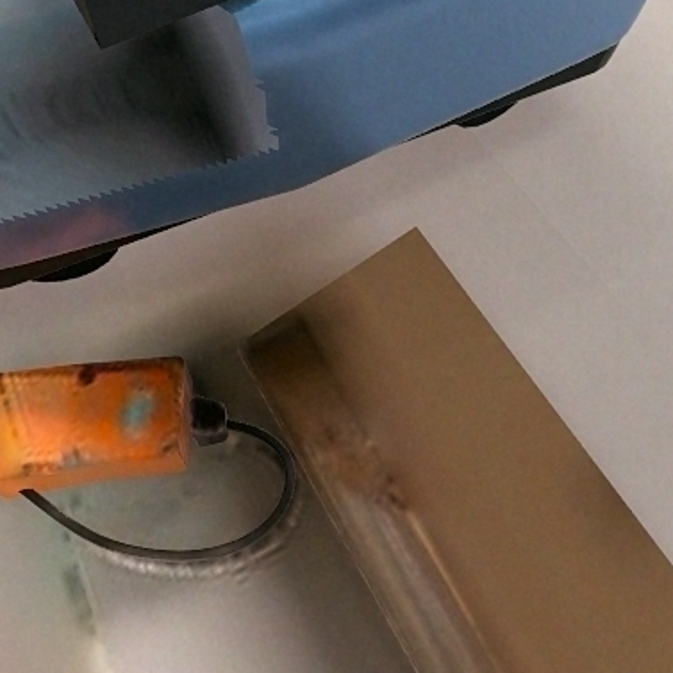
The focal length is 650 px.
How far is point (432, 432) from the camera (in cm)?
56.6
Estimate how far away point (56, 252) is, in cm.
53.3
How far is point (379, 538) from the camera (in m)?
0.530
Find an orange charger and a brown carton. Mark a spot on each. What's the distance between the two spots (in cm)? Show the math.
Orange charger: pixel (65, 445), depth ≈ 53.4 cm
Brown carton: pixel (388, 429), depth ≈ 56.9 cm
Offset across the image ≈ 27.1 cm
Depth offset = 56.9 − 53.4 = 3.5 cm
Total distance = √(offset across the image² + depth offset²) = √(27.1² + 3.5²) = 27.3 cm
